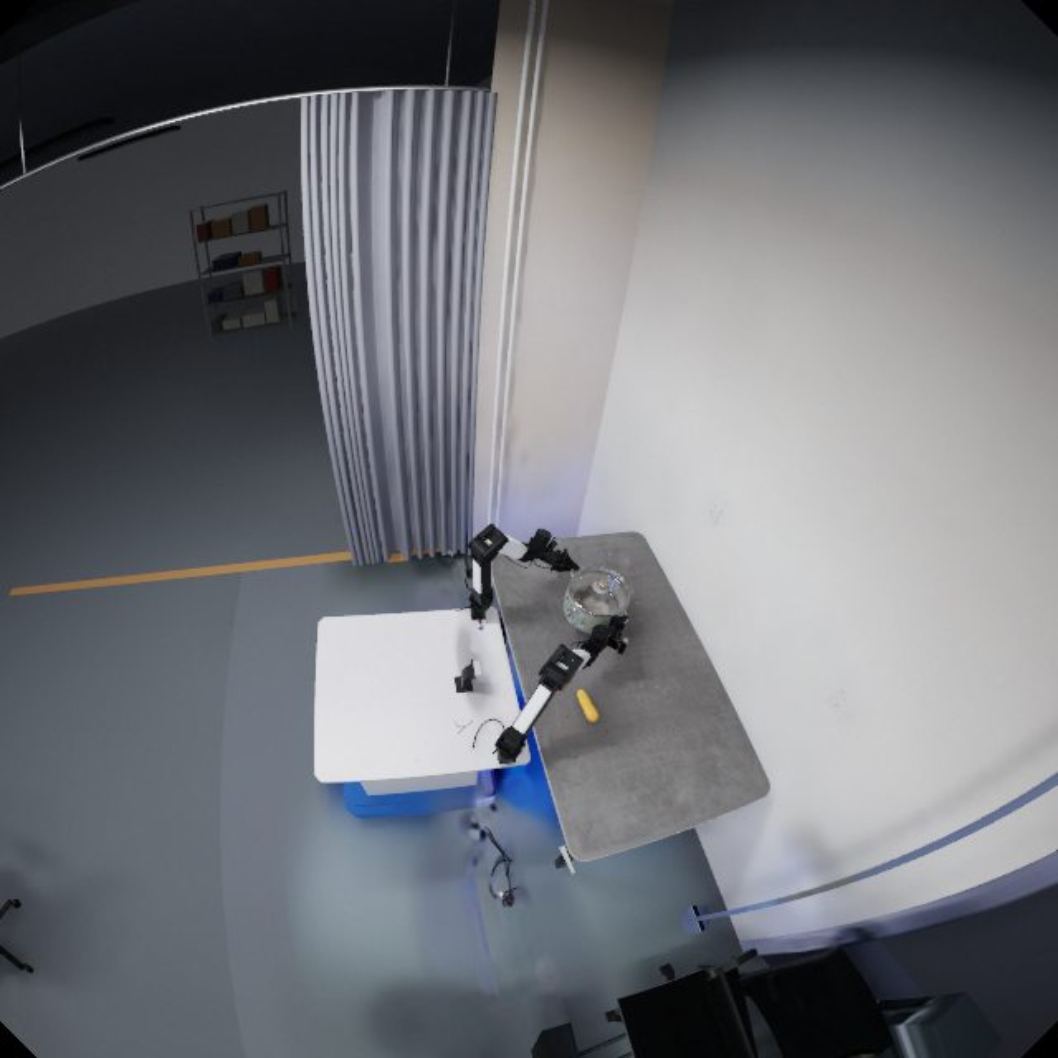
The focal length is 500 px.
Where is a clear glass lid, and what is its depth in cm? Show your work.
Position in the image: (595, 589)
Endpoints: (570, 591), (629, 591)
Apparent size = 629 - 570 = 59 px
Actual size ≈ 22.8 cm
Distance = focal length × actual size / apparent size = 500 × 22.8 / 59 = 193.2 cm
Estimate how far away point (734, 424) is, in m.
1.602
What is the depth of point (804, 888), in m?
1.250
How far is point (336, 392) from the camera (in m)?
2.231
